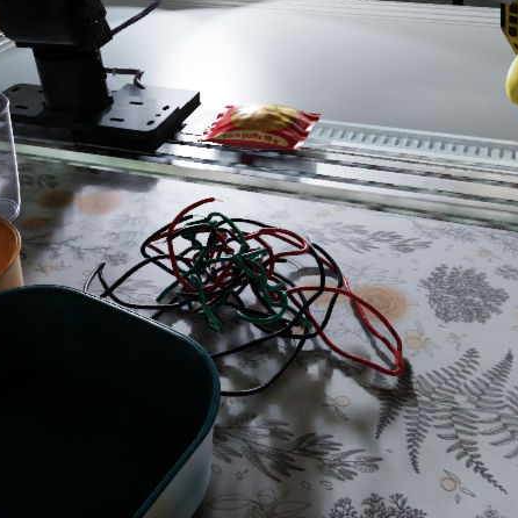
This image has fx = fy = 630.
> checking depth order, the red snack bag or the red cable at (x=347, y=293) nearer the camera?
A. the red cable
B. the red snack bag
A.
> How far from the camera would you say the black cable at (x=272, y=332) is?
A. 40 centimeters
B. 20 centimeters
A.
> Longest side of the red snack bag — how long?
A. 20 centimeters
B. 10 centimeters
B.
